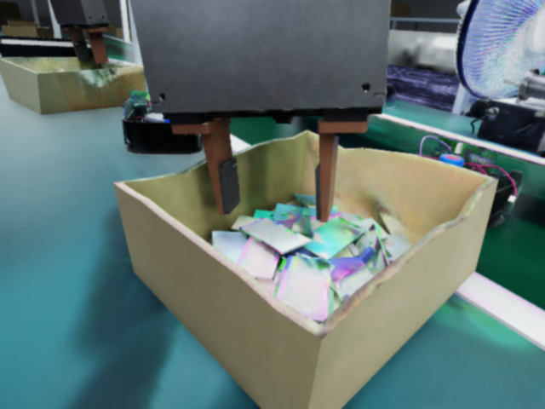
sensor-to-loose board seen at (288, 237) distance (cm): 25.0
sensor-to-spot at pixel (511, 343) distance (cm): 22.6
measured depth of the spot at pixel (216, 352) (cm): 19.2
distance camera to the spot at pixel (278, 313) (cm): 13.2
the spot at pixel (98, 55) camera depth (cm): 71.9
